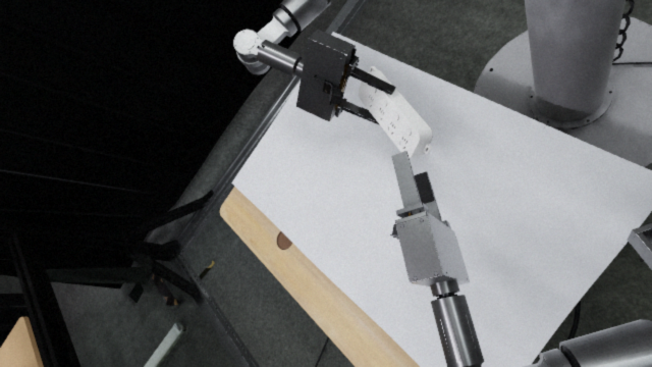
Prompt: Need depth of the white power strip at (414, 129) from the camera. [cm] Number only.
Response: 69

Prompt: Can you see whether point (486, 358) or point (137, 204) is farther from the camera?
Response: point (137, 204)

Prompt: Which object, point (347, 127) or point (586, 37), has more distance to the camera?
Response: point (347, 127)

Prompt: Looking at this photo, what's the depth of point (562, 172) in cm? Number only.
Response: 68

